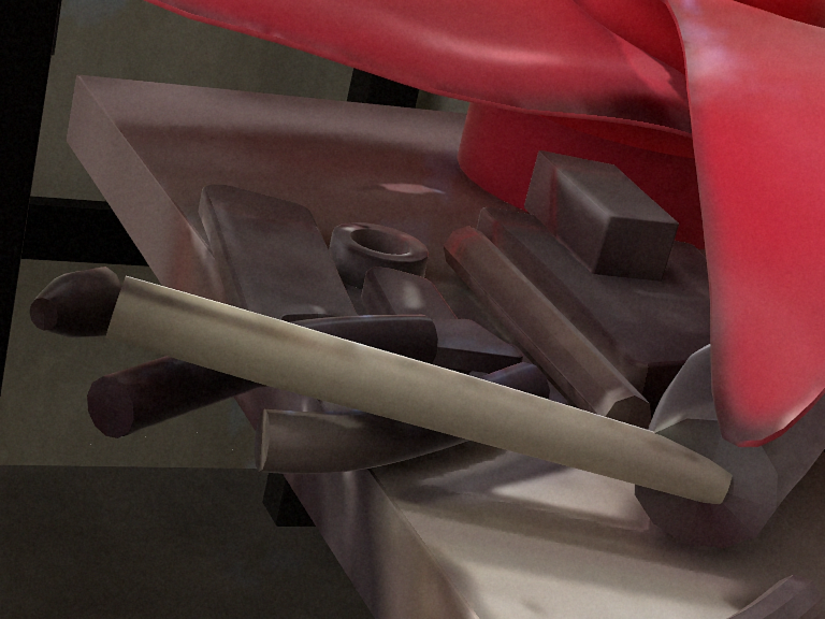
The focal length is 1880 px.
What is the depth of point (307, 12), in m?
0.462
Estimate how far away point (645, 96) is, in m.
0.478
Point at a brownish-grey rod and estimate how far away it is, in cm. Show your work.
Position in the image: (520, 316)
Endpoints: (527, 351), (563, 315)
Size in pixels = sqrt((563 - 527)^2 + (351 - 315)^2) = 51 px
True size ≈ 1.1 cm
Distance = focal length * true size / size in pixels = 1880 * 1.1 / 51 = 40.5 cm
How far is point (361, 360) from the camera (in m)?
0.337
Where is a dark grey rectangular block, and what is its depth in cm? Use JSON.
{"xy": [614, 222], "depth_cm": 43.4}
